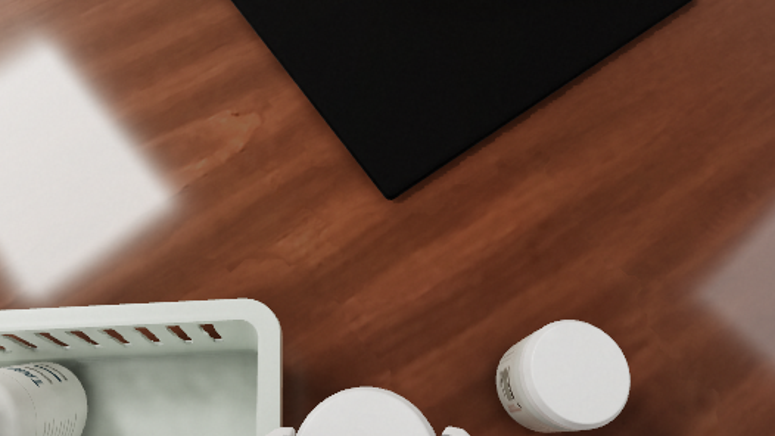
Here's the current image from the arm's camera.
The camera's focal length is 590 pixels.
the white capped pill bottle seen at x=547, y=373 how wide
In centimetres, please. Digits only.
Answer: 4.2
